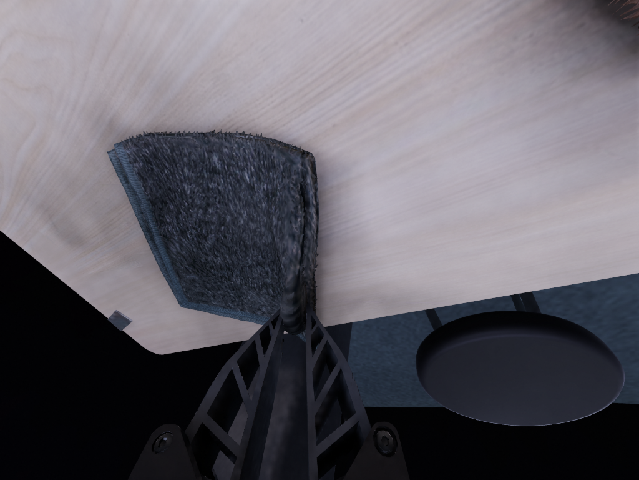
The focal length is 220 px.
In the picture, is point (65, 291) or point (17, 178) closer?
point (17, 178)

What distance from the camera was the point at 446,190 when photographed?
0.371ft

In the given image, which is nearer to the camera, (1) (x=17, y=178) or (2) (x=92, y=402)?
(1) (x=17, y=178)

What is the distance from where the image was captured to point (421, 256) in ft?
0.45

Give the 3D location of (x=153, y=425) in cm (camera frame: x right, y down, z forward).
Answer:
(-66.0, 73.6, 88.2)

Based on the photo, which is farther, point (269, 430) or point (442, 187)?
point (269, 430)

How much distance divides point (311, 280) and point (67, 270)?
0.971ft

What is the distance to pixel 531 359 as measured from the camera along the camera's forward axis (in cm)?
39.7

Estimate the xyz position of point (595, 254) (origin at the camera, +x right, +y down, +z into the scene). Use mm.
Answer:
(140, 7, 113)

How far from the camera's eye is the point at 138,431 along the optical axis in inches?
33.14

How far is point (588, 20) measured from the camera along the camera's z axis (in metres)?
0.07

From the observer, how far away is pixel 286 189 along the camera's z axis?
0.352 feet

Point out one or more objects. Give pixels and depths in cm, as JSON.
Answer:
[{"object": "grey folded cloth", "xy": [222, 255], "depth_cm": 16.4}]

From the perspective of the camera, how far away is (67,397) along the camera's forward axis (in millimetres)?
755

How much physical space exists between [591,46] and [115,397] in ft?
4.34

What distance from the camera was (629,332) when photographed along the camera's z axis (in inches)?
31.17

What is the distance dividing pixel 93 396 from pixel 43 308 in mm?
356

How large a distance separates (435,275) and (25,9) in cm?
26.4
